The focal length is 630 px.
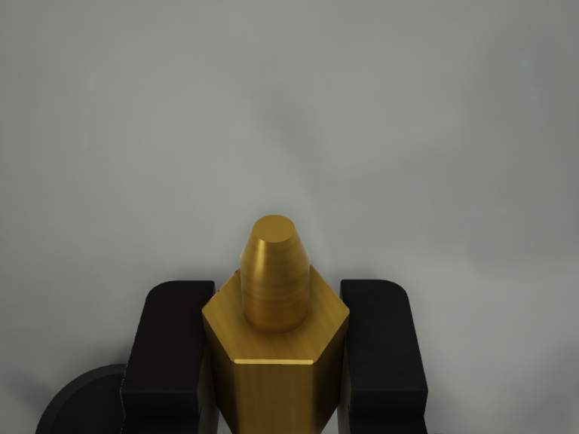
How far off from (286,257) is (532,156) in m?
0.04

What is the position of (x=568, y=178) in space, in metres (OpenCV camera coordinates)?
(0.037, -0.005, 0.084)

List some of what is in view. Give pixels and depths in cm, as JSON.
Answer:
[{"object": "gold hexagonal post", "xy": [283, 326], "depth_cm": 6.5}]

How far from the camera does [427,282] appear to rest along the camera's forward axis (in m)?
0.10

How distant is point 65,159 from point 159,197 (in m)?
0.01

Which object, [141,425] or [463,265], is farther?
[463,265]

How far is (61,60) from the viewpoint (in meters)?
0.07

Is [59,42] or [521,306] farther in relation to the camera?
[521,306]

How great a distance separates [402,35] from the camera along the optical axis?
70 millimetres

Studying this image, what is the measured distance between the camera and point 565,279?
9.7 centimetres

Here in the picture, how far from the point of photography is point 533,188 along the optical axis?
0.278 ft

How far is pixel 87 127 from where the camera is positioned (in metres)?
0.08

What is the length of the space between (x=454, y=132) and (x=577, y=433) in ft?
0.27

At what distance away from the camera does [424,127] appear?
0.08 metres

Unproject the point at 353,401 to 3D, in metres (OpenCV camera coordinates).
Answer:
(0.006, 0.019, 0.063)

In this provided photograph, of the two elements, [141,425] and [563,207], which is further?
[563,207]

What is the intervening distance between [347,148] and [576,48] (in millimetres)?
29

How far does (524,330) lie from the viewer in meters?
0.10
